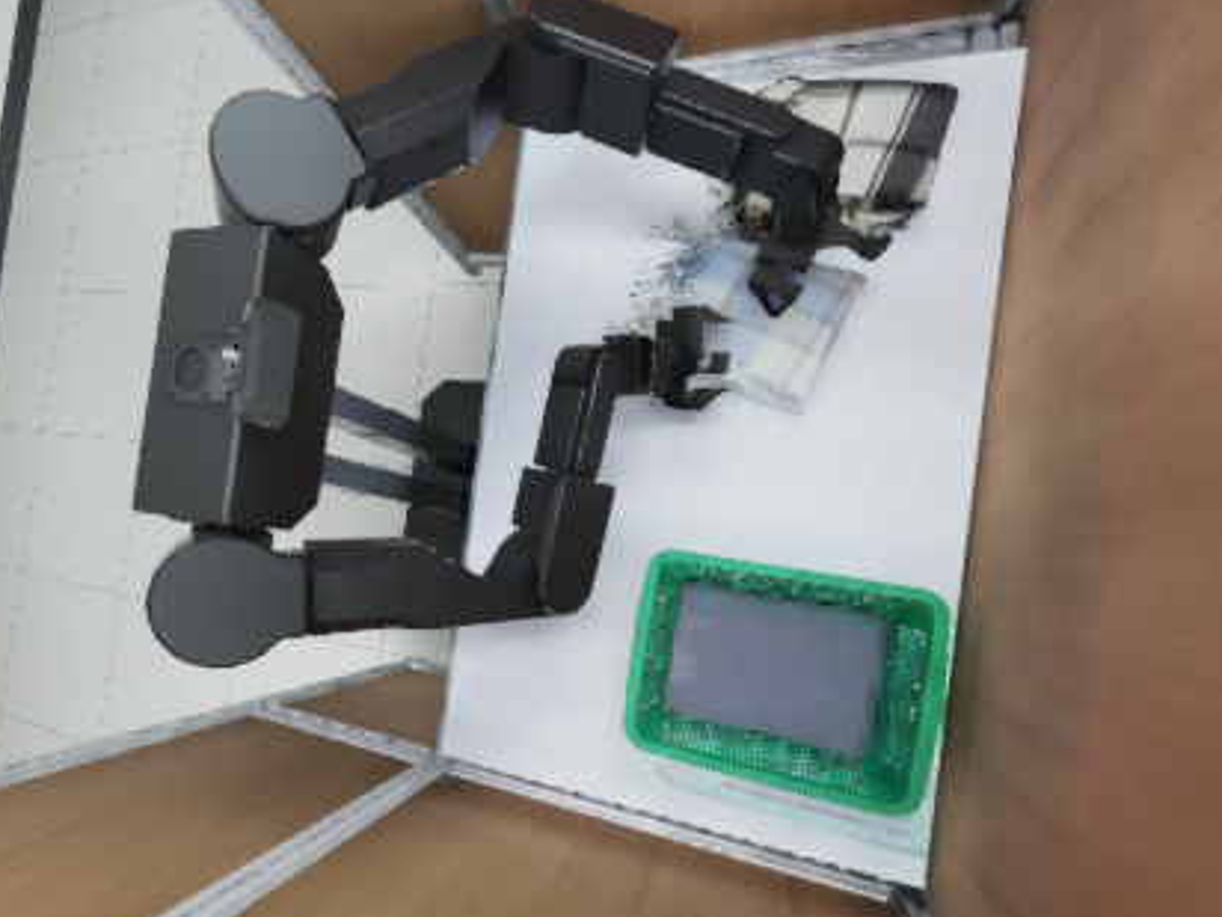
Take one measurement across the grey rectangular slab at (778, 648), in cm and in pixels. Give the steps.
Actual span ≈ 17.9 cm
Edges: (764, 732), (787, 599)
Apparent span = sqrt((787 - 764)^2 + (732 - 599)^2) = 135 px
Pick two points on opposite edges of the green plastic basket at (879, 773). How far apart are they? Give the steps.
Actual span ≈ 26.8 cm
Edges: (769, 786), (803, 569)
Apparent span = sqrt((803 - 769)^2 + (786 - 569)^2) = 220 px
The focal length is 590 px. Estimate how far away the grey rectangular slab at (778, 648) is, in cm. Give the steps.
Distance from the camera = focal length * actual span / apparent span = 590 * 17.9 / 135 = 78.2 cm
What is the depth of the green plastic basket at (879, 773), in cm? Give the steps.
Distance from the camera = focal length * actual span / apparent span = 590 * 26.8 / 220 = 71.9 cm
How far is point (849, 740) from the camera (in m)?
0.754
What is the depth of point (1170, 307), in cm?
43.5
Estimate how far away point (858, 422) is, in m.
0.815
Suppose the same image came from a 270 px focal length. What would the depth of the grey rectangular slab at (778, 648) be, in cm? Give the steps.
Distance from the camera = focal length * actual span / apparent span = 270 * 17.9 / 135 = 35.8 cm
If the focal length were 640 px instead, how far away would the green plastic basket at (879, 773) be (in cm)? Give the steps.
Distance from the camera = focal length * actual span / apparent span = 640 * 26.8 / 220 = 78.0 cm
